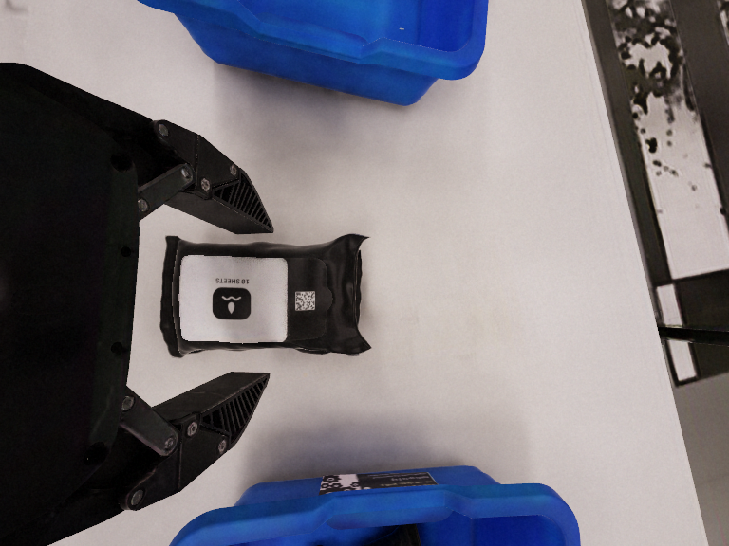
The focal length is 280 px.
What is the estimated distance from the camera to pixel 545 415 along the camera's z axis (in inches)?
10.24

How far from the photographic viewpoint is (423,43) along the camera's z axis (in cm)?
26.0

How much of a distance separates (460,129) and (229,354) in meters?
0.295

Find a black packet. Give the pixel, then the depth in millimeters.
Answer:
(307, 278), 173 millimeters

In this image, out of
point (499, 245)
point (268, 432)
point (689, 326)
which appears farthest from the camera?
point (689, 326)

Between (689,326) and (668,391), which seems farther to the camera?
(689,326)

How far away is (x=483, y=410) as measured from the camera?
25.0cm

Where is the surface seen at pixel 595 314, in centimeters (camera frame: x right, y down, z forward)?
(23.4, 4.2, 28.0)

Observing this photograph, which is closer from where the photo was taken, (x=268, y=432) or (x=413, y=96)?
(x=268, y=432)

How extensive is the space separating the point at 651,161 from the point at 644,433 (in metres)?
1.623

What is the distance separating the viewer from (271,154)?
0.240 meters

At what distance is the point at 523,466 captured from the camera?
251 millimetres

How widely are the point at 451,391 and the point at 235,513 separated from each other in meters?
0.178

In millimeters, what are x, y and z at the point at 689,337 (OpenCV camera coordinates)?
(1243, 249, 1061)

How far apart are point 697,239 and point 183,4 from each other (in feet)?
6.607

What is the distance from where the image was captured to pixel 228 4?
165mm

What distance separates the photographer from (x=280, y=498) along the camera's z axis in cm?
18.2

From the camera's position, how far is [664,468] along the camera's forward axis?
0.907ft
